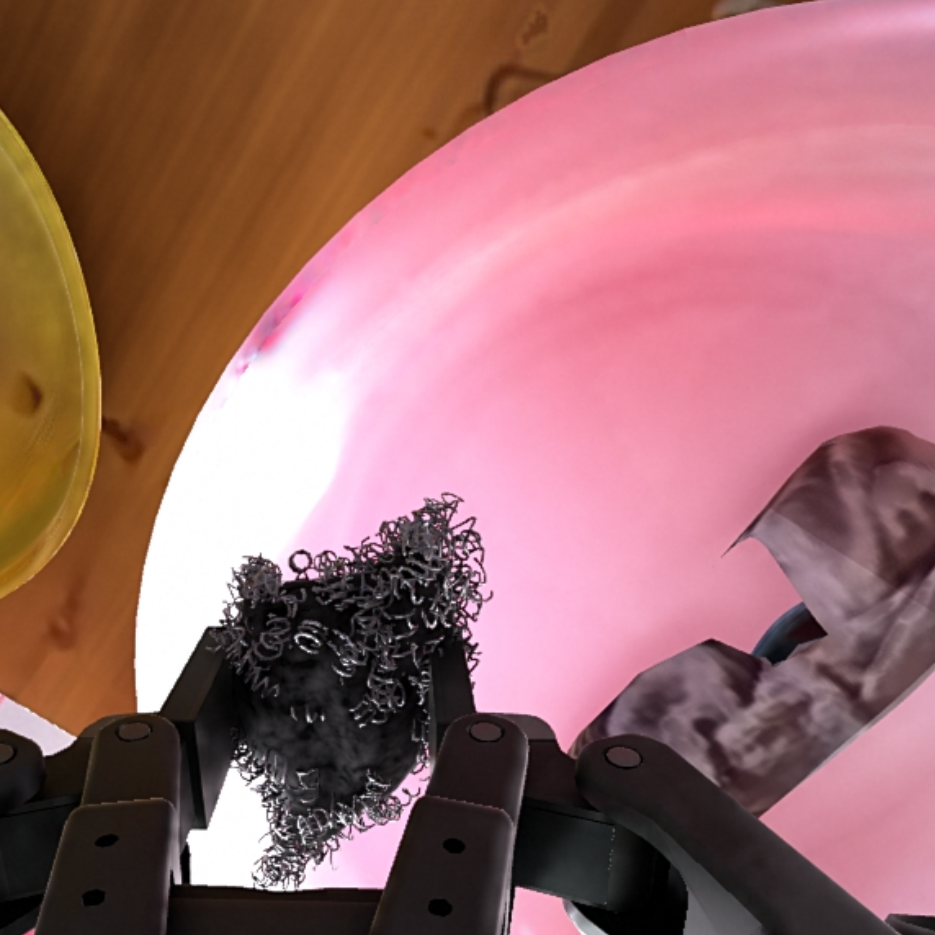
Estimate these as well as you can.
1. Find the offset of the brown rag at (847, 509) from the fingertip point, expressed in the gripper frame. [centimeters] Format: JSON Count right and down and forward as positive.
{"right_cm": 15.4, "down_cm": -0.5, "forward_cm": 10.3}
